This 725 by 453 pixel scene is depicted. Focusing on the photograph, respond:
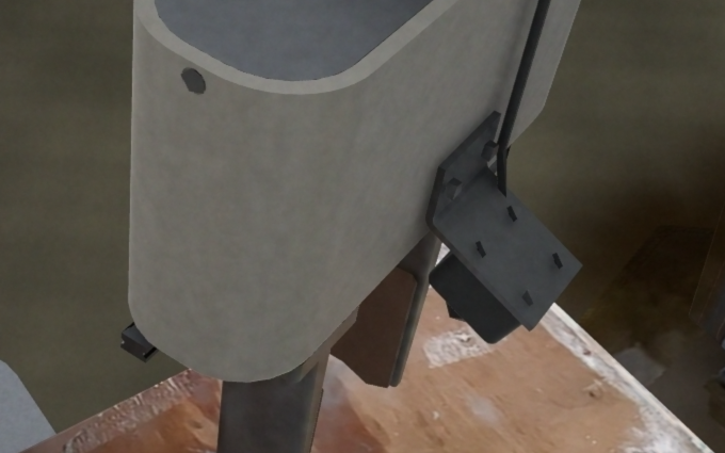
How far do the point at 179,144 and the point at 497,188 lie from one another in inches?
4.18

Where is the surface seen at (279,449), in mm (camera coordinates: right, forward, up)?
(-22, 373, -60)

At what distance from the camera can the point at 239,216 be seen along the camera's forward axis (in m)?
0.259

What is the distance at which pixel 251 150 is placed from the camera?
0.247 metres

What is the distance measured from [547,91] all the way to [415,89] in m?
0.108

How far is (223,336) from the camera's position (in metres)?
0.284

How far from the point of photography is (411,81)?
0.266 meters

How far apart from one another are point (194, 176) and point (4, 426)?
3.508ft

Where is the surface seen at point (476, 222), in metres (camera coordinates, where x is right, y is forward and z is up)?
(0.027, 0.327, 0.001)

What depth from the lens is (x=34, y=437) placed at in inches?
49.61

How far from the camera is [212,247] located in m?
0.267

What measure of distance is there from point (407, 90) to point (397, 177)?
2.8cm

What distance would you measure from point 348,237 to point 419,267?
0.110m

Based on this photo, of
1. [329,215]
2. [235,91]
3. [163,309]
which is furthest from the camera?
[163,309]

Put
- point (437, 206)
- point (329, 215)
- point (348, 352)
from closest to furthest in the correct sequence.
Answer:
point (329, 215) → point (437, 206) → point (348, 352)

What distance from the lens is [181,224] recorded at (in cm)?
26.7

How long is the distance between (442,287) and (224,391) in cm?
7.5

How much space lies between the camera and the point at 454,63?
28.5cm

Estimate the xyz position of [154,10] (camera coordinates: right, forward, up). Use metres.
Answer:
(-0.037, 0.248, 0.039)

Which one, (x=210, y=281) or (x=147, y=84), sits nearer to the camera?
(x=147, y=84)

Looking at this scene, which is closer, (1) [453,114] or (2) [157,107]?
(2) [157,107]

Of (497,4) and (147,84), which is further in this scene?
(497,4)

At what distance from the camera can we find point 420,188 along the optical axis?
0.310 m
